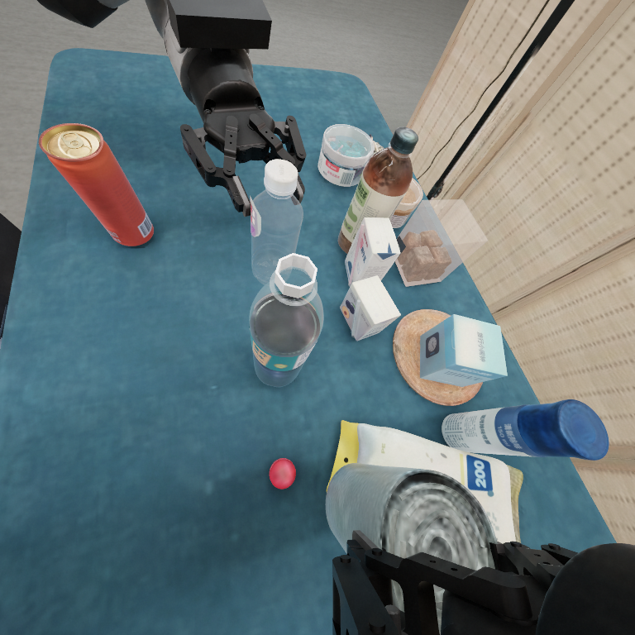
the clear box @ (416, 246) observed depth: 421 mm
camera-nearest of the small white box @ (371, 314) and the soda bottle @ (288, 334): the soda bottle
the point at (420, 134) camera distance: 1206 mm
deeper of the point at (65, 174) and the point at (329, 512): the point at (65, 174)
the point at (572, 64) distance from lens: 693 mm
